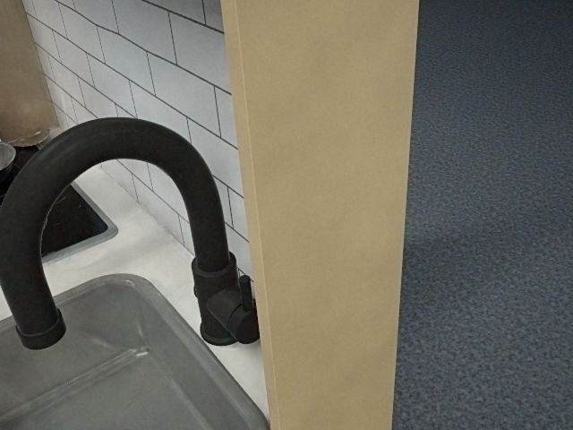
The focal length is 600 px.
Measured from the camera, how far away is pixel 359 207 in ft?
0.83

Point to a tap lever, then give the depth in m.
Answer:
(239, 324), 0.395 m

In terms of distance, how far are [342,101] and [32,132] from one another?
2.126ft

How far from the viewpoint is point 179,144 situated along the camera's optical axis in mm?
351

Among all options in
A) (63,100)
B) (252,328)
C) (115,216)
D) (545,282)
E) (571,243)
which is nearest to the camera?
(252,328)

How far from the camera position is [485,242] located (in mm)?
1562

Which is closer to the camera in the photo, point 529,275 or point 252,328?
point 252,328

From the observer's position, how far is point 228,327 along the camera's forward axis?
0.40m

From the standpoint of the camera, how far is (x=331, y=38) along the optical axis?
205 millimetres

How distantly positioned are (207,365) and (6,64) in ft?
1.62

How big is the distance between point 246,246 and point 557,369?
1008 mm

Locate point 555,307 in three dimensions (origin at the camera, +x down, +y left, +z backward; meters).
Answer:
(0.210, -0.610, -1.350)

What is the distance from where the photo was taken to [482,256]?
4.969ft

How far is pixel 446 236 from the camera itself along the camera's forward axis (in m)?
1.59

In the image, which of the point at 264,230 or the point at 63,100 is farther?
the point at 63,100

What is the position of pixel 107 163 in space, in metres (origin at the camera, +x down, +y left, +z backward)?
(-0.057, 0.197, -0.657)

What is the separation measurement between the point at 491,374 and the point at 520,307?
0.22m

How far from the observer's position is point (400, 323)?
133.7 cm
